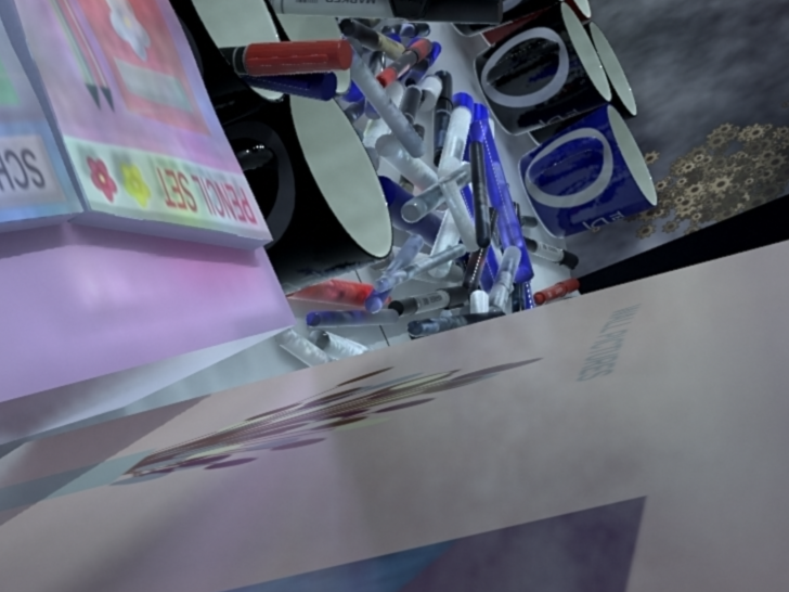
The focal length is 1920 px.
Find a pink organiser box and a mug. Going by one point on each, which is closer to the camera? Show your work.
Pink organiser box: at (60, 300), depth ≈ 56.5 cm
Mug: at (597, 190), depth ≈ 155.8 cm
Compare the depths: 56.5 < 155.8
Closer: pink organiser box
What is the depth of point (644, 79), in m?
1.754
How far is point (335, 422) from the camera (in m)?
0.538
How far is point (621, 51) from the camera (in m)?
1.809
